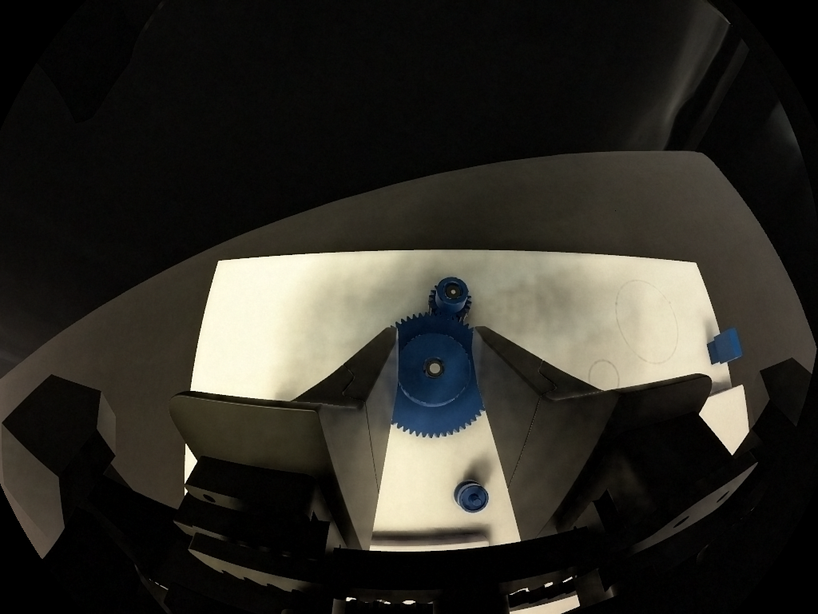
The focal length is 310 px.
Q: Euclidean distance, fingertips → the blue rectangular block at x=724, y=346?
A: 21.5 centimeters
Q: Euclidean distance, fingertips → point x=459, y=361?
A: 2.8 centimeters
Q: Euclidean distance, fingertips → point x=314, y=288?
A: 9.2 centimeters
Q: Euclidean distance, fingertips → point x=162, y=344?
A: 18.9 centimeters
